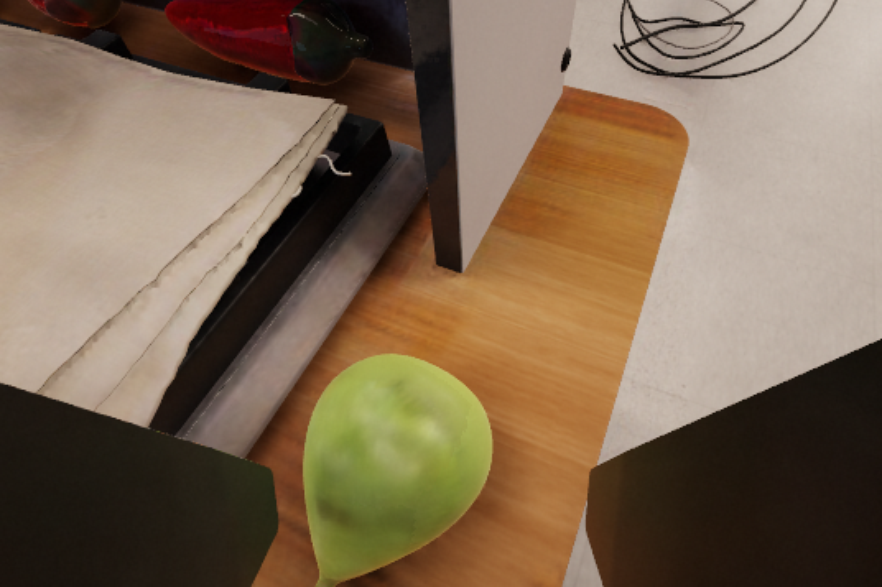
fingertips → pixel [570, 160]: 12.6 centimeters
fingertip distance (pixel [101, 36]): 18.0 centimeters
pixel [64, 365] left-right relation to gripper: left
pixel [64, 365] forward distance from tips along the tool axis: 1.6 centimeters
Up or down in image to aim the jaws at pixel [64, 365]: up
